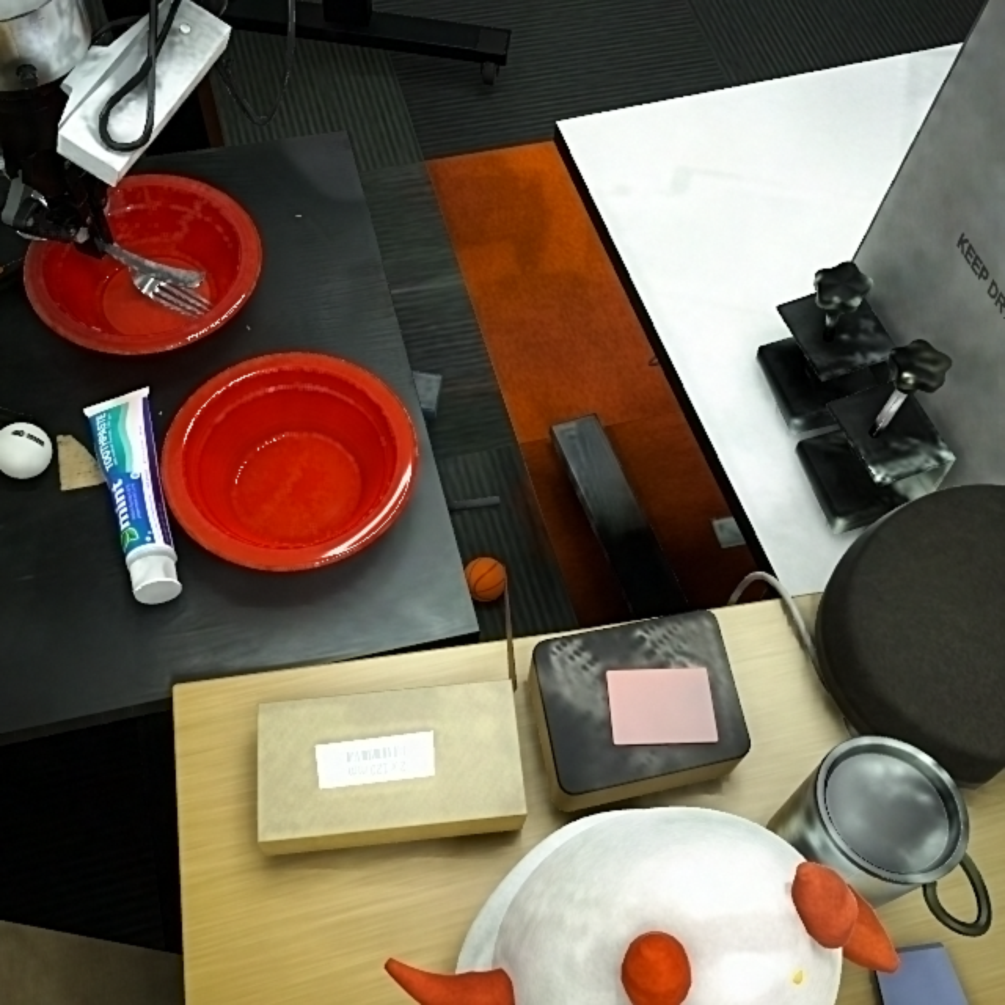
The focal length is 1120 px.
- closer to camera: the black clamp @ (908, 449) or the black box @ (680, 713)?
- It looks like the black box is nearer.
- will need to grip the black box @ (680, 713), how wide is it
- Looks like 125 millimeters.
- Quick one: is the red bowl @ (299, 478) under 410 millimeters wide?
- yes
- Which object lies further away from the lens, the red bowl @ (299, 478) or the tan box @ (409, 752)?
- The red bowl, it's more distant.
